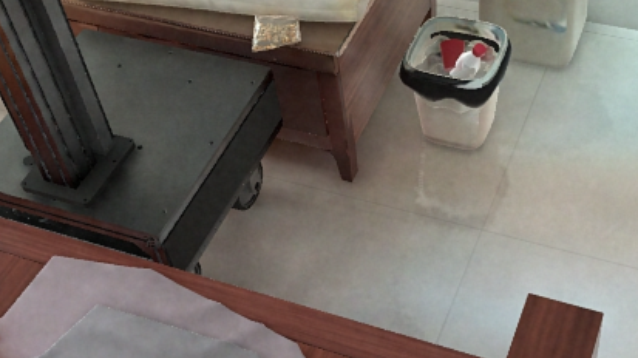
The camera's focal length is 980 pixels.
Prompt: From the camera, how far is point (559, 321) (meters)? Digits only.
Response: 1.50

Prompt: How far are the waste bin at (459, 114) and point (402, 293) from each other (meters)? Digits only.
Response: 0.48

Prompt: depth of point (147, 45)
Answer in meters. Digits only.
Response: 2.35

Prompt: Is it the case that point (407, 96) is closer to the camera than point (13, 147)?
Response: Nope.

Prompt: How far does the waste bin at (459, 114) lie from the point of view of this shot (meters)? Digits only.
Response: 2.45

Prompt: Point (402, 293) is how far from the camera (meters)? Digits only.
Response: 2.29

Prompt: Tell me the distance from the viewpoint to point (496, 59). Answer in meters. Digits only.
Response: 2.37

